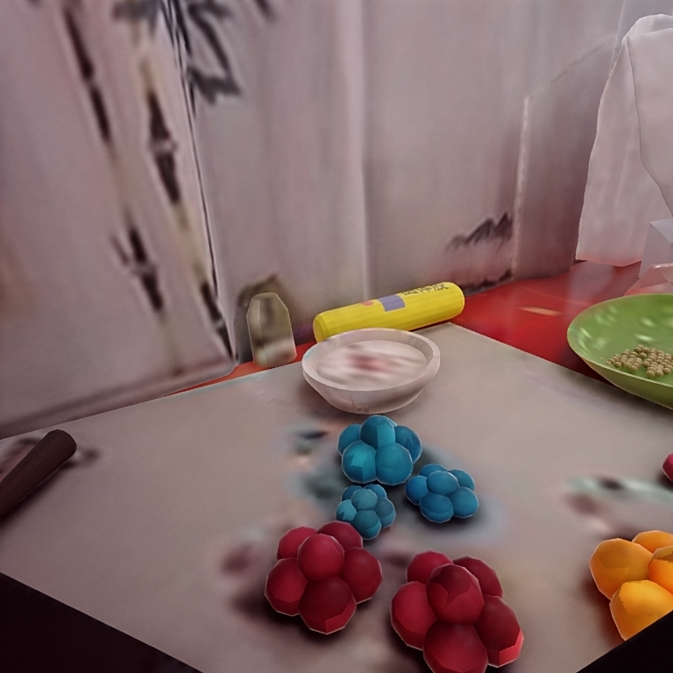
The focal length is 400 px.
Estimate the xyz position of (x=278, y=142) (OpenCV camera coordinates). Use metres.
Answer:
(-0.031, -0.102, 0.212)

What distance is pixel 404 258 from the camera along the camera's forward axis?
0.284 metres

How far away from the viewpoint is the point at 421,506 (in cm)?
12.0

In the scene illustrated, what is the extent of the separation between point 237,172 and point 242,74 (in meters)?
0.045

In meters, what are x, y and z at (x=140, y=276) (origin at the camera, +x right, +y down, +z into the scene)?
(-0.090, -0.027, 0.184)

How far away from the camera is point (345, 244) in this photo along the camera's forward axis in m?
0.235

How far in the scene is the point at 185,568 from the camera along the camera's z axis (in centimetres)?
11.3

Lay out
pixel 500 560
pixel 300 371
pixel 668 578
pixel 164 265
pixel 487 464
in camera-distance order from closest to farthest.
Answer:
pixel 668 578 → pixel 500 560 → pixel 487 464 → pixel 164 265 → pixel 300 371

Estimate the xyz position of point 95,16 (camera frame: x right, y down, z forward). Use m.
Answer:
(-0.086, -0.114, 0.144)

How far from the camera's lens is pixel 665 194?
0.765 ft

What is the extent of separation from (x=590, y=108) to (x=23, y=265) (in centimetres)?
35.5

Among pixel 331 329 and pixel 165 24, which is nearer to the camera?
pixel 165 24

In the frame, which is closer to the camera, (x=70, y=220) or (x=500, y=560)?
(x=500, y=560)

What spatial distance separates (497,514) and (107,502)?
129 mm

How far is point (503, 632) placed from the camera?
0.082 metres

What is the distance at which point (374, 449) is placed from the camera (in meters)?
0.134

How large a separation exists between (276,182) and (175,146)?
2.26 inches

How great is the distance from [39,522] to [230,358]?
11.4 centimetres

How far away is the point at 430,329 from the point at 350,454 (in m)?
0.134

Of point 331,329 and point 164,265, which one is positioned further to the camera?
point 331,329

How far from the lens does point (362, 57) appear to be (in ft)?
0.720

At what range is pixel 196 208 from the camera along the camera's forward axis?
0.191 m

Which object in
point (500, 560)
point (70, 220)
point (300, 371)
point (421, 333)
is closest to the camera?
point (500, 560)
